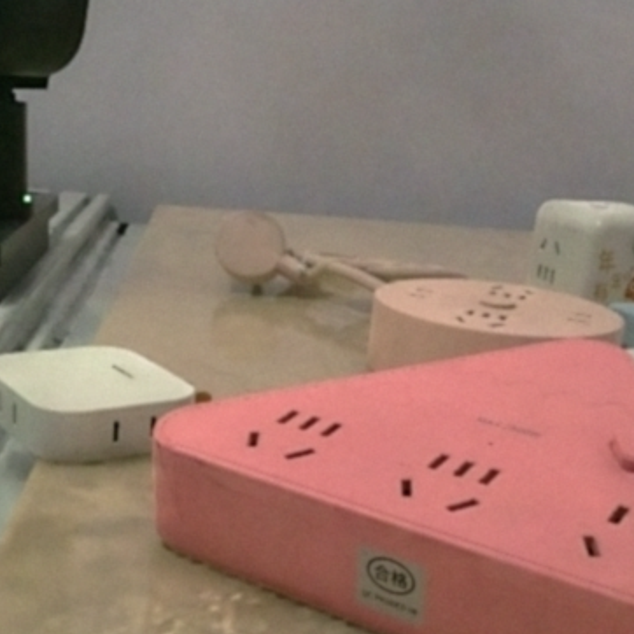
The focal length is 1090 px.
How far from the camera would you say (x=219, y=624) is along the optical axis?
236 mm

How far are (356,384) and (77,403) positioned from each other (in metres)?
0.09

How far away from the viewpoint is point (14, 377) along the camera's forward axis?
1.118 ft

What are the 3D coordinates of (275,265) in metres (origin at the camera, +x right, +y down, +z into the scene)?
(-0.022, -0.026, 0.566)

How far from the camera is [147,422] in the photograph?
33.0cm

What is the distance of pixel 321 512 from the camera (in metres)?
0.24

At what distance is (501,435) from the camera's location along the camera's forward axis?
262 mm

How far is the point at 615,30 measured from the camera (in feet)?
2.98

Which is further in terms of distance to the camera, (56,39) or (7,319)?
(56,39)

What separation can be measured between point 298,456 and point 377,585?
3.8cm

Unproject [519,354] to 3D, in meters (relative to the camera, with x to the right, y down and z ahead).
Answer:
(0.056, 0.011, 0.306)

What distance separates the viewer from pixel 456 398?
0.28 meters

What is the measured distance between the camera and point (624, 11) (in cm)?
90.6

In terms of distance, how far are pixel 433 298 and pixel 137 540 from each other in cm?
21.2

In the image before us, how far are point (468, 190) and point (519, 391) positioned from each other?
0.66 m
